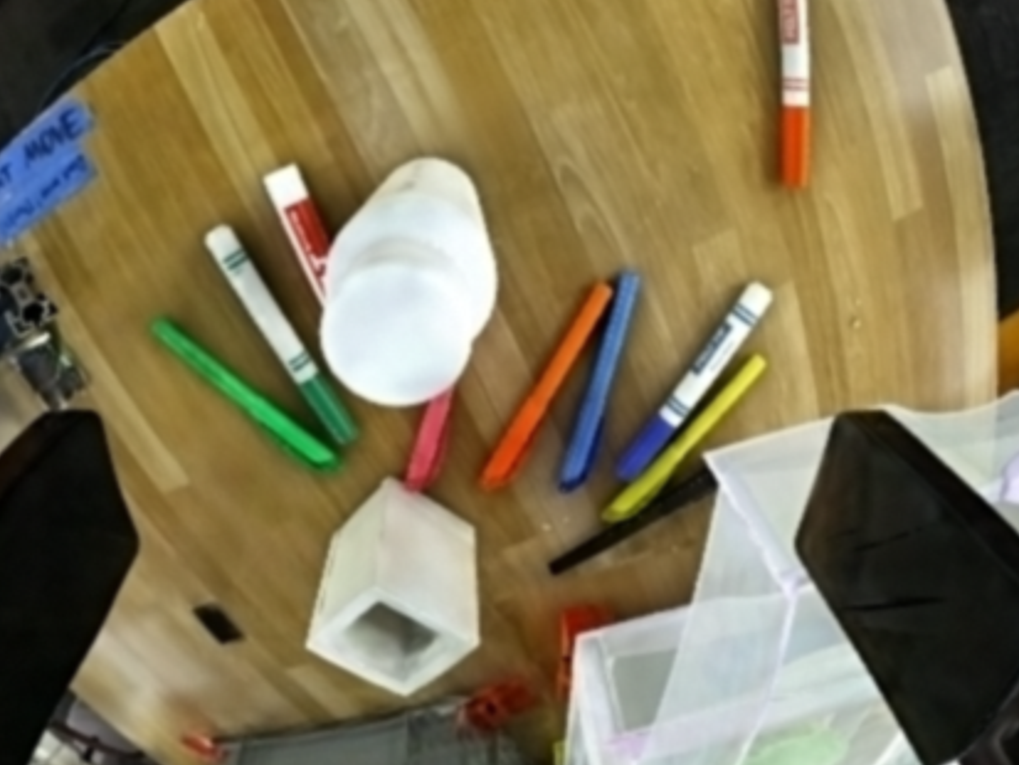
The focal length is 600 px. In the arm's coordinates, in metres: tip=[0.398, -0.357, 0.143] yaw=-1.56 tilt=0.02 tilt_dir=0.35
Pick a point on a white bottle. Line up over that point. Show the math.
White bottle: at (420, 210)
Where the gripper would land: (460, 298)
Error right in the picture: about -0.010 m
Error up in the picture: about 0.013 m
Picture right, in the arm's axes = (cos(yaw), sin(yaw)) = (cos(-1.56), sin(-1.56)) = (0.011, -1.000)
Picture up, in the arm's axes = (-sin(yaw), cos(yaw)) = (1.000, 0.011)
Move = error right * picture right + error up * picture up = -0.010 * (0.011, -1.000) + 0.013 * (1.000, 0.011) = (0.013, 0.010) m
New position = tip + move = (0.398, -0.357) + (0.013, 0.010) = (0.411, -0.347) m
Distance to move = sqrt(0.013^2 + 0.010^2) = 0.016 m
Lined up before the move (within 0.02 m)? 0.016 < 0.02, so yes
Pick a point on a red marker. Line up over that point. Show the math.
Red marker: at (302, 235)
Where the gripper would land: (460, 298)
Error right in the picture: about -0.075 m
Error up in the picture: about -0.019 m, ignoring height (the point only appears above the landing spot because of the viewpoint)
Picture right, in the arm's axes = (cos(yaw), sin(yaw)) = (cos(-1.56), sin(-1.56)) = (0.011, -1.000)
Picture up, in the arm's axes = (-sin(yaw), cos(yaw)) = (1.000, 0.011)
Move = error right * picture right + error up * picture up = -0.075 * (0.011, -1.000) + (-0.019) * (1.000, 0.011) = (-0.020, 0.075) m
New position = tip + move = (0.398, -0.357) + (-0.020, 0.075) = (0.378, -0.282) m
Distance to move = sqrt((-0.020)^2 + 0.075^2) = 0.078 m
Lined up before the move (within 0.02 m)? 0.078 >= 0.02, so no
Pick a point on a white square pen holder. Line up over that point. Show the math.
White square pen holder: at (368, 600)
Where the gripper would land: (460, 298)
Error right in the picture: about -0.043 m
Error up in the picture: about -0.179 m
Picture right, in the arm's axes = (cos(yaw), sin(yaw)) = (cos(-1.56), sin(-1.56)) = (0.011, -1.000)
Picture up, in the arm's axes = (-sin(yaw), cos(yaw)) = (1.000, 0.011)
Move = error right * picture right + error up * picture up = -0.043 * (0.011, -1.000) + (-0.179) * (1.000, 0.011) = (-0.179, 0.041) m
New position = tip + move = (0.398, -0.357) + (-0.179, 0.041) = (0.219, -0.316) m
Distance to move = sqrt((-0.179)^2 + 0.041^2) = 0.184 m
Lined up before the move (within 0.02 m)? 0.184 >= 0.02, so no
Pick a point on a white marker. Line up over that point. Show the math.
White marker: at (284, 349)
Where the gripper would land: (460, 298)
Error right in the picture: about -0.091 m
Error up in the picture: about -0.080 m
Picture right, in the arm's axes = (cos(yaw), sin(yaw)) = (cos(-1.56), sin(-1.56)) = (0.011, -1.000)
Picture up, in the arm's axes = (-sin(yaw), cos(yaw)) = (1.000, 0.011)
Move = error right * picture right + error up * picture up = -0.091 * (0.011, -1.000) + (-0.080) * (1.000, 0.011) = (-0.081, 0.090) m
New position = tip + move = (0.398, -0.357) + (-0.081, 0.090) = (0.317, -0.267) m
Distance to move = sqrt((-0.081)^2 + 0.090^2) = 0.121 m
Lined up before the move (within 0.02 m)? 0.121 >= 0.02, so no
